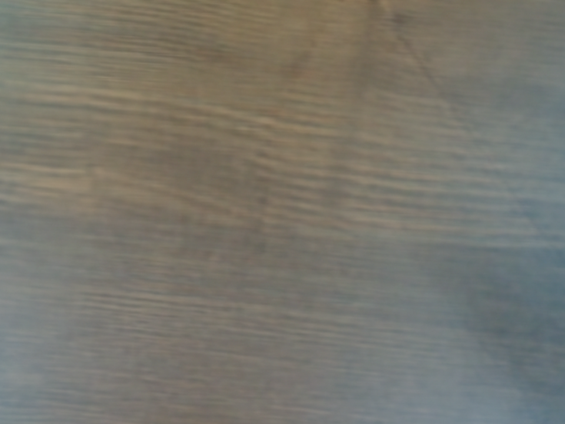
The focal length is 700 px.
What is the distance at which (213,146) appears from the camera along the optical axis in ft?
0.688

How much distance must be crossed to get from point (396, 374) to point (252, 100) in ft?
0.333

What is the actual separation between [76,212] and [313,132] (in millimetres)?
76

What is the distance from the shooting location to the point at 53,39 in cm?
20.0

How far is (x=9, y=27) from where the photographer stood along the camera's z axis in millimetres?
199

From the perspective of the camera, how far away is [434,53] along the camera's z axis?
20.5cm

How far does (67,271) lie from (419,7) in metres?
0.133

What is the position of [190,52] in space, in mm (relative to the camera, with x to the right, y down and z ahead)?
(-27, -46, 203)

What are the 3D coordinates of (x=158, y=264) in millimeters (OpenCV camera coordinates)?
(-39, 16, 219)

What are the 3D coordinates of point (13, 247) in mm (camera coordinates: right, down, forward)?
(-83, 11, 216)

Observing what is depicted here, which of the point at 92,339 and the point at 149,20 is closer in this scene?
the point at 149,20

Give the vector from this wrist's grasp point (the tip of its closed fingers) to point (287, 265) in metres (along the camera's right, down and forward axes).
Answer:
(-0.006, 0.004, 0.132)

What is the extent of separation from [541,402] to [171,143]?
150mm

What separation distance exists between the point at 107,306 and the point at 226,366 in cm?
4.3

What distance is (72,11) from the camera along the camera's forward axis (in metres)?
0.199

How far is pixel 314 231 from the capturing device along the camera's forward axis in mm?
218

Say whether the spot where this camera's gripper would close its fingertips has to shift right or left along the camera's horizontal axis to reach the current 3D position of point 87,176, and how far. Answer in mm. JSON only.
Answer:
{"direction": "left", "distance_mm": 66}

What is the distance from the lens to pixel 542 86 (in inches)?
8.20

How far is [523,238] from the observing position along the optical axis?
0.221 metres

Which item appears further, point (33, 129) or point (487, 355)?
point (487, 355)

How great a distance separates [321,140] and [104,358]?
0.324 ft

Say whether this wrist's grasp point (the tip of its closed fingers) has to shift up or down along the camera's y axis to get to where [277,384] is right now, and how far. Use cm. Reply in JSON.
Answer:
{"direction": "down", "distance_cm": 4.4}

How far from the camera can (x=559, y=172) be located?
215mm

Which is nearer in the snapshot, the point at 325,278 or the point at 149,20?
the point at 149,20

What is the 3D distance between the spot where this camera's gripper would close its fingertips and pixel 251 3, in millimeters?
133
